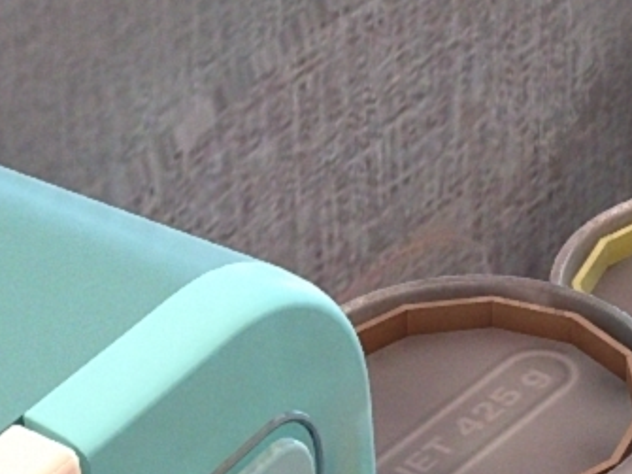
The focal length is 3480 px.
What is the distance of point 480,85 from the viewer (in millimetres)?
691

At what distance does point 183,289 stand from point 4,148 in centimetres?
12.4

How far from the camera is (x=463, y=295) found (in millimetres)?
587

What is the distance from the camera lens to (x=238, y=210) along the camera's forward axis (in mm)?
641

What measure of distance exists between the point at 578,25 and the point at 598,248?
8.8 cm

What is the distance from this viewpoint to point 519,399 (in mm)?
570

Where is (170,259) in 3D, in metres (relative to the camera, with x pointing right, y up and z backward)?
(-0.020, -0.003, -0.472)

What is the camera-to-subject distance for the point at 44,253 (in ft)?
1.554

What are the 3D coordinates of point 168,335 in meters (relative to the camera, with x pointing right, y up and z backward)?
(-0.019, -0.013, -0.457)

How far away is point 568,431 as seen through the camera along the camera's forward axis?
22.13 inches

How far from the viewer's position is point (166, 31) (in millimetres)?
607

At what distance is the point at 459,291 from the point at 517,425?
3.3 centimetres

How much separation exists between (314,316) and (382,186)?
0.661ft

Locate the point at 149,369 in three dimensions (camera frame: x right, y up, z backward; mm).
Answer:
(-21, -17, -451)

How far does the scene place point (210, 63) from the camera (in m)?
0.619

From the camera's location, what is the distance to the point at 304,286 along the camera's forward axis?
47.7 cm
